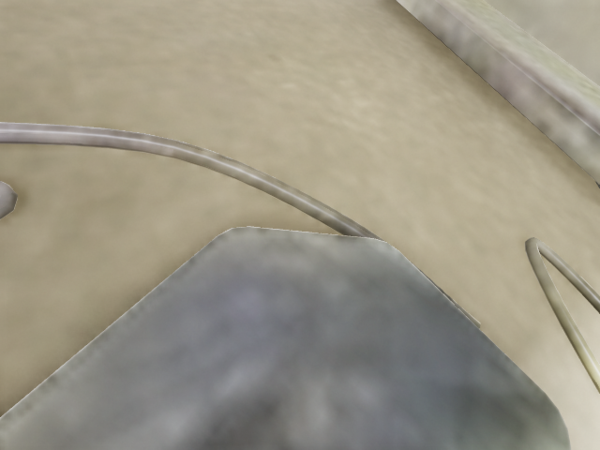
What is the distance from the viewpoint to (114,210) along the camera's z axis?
0.117 meters

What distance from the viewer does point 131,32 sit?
181 mm

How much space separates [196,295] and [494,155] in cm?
21.3

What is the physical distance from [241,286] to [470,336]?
2.75 inches

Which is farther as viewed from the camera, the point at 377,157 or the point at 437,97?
the point at 437,97

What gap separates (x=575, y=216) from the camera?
0.187 m

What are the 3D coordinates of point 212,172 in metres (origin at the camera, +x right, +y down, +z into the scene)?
(-0.041, -0.025, 0.139)

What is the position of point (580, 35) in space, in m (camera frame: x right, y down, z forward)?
(0.225, -0.152, 0.239)

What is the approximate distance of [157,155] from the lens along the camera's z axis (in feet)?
0.440

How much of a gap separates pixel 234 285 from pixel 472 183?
0.536 ft

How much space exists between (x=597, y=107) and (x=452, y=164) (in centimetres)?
11.0

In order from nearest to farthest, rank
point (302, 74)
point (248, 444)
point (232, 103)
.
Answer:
point (248, 444)
point (232, 103)
point (302, 74)

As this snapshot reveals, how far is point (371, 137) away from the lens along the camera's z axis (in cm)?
18.1

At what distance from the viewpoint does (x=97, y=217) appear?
114 mm

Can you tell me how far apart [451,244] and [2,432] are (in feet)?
0.540

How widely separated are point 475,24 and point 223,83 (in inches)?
8.07

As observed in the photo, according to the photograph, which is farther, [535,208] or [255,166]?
[535,208]

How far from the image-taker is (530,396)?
0.276 ft

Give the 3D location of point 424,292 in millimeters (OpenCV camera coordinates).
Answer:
(39, 21, 94)

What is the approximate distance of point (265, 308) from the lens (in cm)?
8.0

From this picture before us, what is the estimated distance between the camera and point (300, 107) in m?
0.181

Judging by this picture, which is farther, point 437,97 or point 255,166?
point 437,97

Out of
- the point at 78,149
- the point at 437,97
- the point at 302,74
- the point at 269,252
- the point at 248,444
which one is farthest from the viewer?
the point at 437,97
